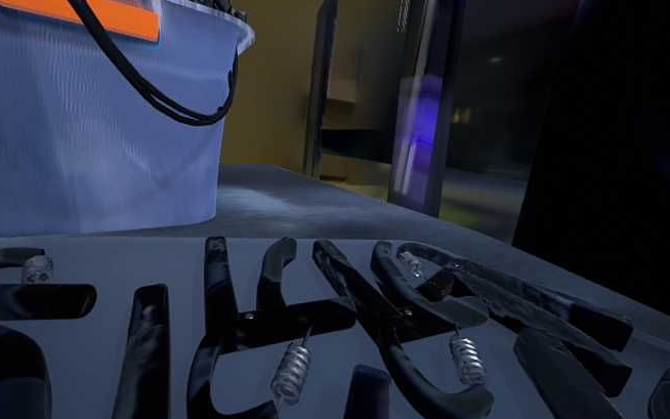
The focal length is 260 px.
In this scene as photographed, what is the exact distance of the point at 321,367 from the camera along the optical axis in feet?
0.422

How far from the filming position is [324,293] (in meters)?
0.188

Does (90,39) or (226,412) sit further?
(90,39)

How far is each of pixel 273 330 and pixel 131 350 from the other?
5.8 centimetres

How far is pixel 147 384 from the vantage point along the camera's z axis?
0.088 m

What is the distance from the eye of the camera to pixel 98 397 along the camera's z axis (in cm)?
9.8

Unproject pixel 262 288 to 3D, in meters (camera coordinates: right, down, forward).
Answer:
(-0.043, 0.046, 0.150)

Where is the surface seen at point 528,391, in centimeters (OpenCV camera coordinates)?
(9.5, 9.0, 13.5)

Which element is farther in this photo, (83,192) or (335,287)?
(83,192)

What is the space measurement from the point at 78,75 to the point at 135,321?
0.693 ft

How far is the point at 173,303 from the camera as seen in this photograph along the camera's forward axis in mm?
154

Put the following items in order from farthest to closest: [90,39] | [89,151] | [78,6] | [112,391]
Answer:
[89,151] → [90,39] → [78,6] → [112,391]

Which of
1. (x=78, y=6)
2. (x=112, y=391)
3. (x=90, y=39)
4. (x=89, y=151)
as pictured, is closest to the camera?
(x=112, y=391)

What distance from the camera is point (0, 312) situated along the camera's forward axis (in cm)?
12.0

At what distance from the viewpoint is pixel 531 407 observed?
127 millimetres

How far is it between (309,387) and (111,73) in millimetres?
275

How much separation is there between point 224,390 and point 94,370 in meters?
0.057

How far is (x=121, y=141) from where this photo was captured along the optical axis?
22.4 cm

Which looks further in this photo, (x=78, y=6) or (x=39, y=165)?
(x=39, y=165)

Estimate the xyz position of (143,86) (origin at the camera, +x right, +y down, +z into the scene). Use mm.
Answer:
(-126, -80, 161)

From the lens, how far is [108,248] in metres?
0.196

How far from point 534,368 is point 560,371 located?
0.60 inches

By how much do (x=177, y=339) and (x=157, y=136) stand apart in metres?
0.196
